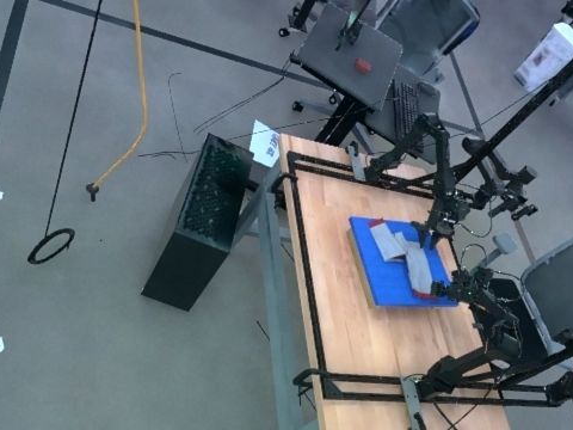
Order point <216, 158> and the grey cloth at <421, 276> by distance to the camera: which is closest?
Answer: the grey cloth at <421, 276>
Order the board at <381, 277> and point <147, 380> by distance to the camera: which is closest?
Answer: the board at <381, 277>
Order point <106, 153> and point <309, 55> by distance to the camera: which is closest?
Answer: point <309, 55>
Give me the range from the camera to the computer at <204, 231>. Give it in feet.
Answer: 7.3 feet
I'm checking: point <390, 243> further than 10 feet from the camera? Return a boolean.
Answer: false
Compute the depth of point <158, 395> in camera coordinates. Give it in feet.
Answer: 7.7 feet
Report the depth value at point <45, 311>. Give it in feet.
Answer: 7.7 feet
